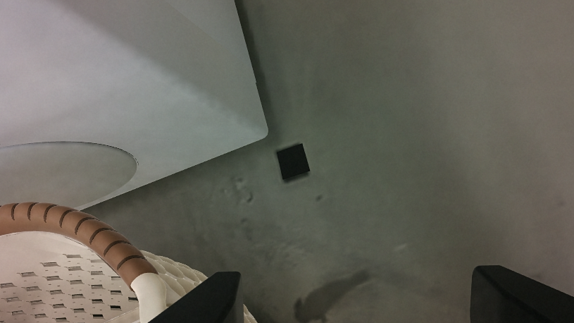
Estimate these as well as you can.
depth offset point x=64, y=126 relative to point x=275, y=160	-4.4 in
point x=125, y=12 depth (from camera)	9.6 in
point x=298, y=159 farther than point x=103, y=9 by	6.2 in
